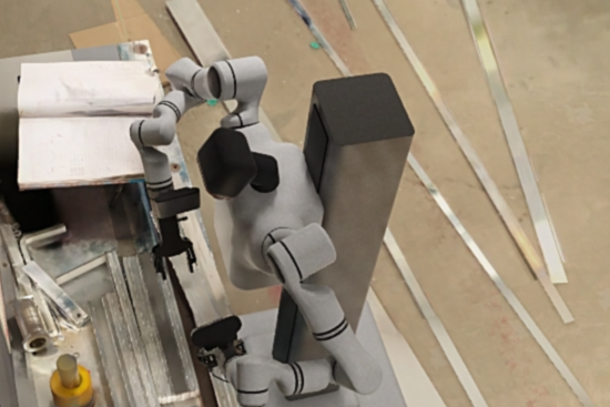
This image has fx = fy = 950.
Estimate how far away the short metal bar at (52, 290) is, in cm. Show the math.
Real span ~ 18.6 cm
Edge pixels: (26, 264), (81, 319)
Span in the image = sqrt((81 - 26)**2 + (319 - 264)**2) = 78 px
Depth = focal length * real span / span in the image = 950 * 18.6 / 78 = 226.5 cm
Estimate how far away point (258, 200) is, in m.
1.85
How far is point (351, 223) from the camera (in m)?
1.95
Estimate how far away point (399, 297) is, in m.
3.24
